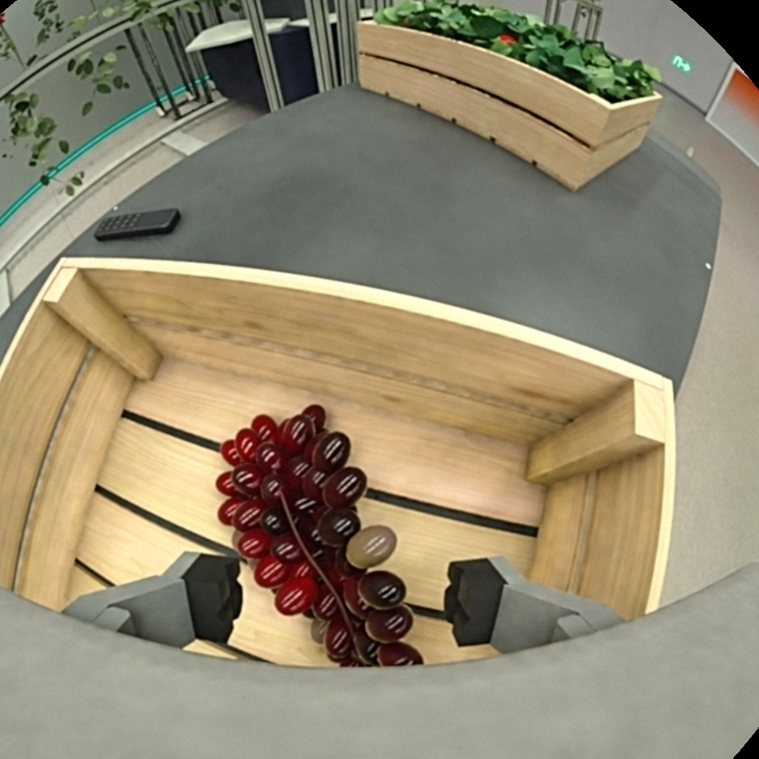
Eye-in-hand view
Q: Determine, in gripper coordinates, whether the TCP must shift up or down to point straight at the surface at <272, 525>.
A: It's down in the gripper's frame.
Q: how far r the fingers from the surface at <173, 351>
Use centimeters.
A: Something like 25.2 centimeters.
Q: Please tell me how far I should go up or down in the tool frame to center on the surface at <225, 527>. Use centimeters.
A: It's 5.0 centimeters down in the gripper's frame.
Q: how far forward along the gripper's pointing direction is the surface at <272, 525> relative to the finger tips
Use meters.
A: Estimated 0.115 meters.
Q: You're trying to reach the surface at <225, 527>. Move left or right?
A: Left, judging by the image.
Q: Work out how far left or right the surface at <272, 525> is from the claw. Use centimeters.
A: 4.3 centimeters to the left.
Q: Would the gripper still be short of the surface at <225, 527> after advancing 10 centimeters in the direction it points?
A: yes
